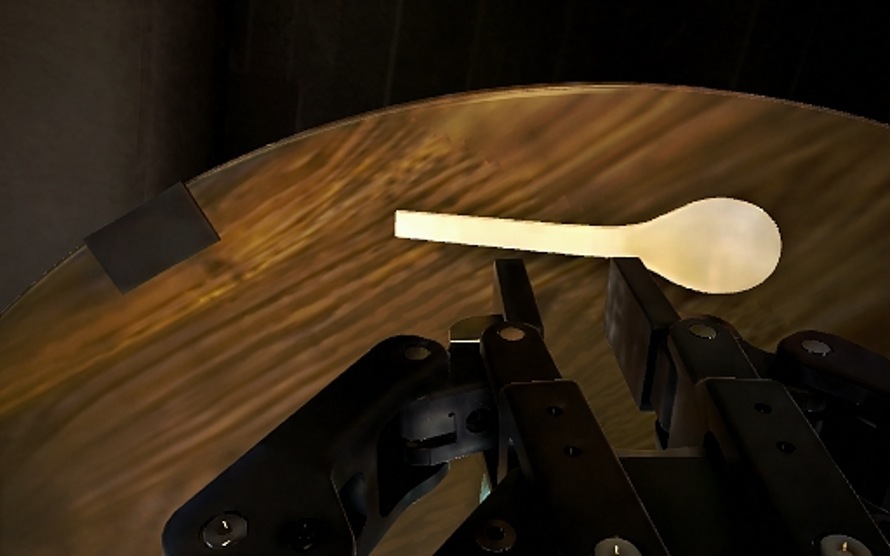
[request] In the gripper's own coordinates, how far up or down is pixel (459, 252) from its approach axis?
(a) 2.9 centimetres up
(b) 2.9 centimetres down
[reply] b
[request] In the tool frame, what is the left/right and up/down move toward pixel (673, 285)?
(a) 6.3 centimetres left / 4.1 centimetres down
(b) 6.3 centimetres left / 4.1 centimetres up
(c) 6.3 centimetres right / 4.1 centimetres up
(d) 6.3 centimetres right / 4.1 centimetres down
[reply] d
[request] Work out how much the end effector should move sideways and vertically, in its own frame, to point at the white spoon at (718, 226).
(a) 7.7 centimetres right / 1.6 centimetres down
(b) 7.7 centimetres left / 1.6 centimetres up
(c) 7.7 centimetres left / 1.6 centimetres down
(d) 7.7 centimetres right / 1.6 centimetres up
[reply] a
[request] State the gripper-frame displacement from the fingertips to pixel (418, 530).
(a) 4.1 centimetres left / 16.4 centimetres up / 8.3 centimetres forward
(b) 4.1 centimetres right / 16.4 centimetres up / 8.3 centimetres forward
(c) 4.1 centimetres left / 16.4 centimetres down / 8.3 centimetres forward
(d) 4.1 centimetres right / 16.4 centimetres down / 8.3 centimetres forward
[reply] c
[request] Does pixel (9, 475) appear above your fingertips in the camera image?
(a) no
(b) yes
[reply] a
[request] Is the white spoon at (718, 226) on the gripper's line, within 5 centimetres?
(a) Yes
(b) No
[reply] b
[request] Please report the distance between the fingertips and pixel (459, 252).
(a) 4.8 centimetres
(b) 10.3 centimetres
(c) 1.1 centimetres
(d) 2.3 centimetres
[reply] b
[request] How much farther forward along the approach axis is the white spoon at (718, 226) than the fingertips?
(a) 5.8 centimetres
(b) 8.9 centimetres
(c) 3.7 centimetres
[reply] b
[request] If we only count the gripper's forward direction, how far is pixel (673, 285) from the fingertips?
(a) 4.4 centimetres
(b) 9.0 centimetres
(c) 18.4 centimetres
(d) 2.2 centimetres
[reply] b
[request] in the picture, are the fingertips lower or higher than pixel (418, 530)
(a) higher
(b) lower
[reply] a
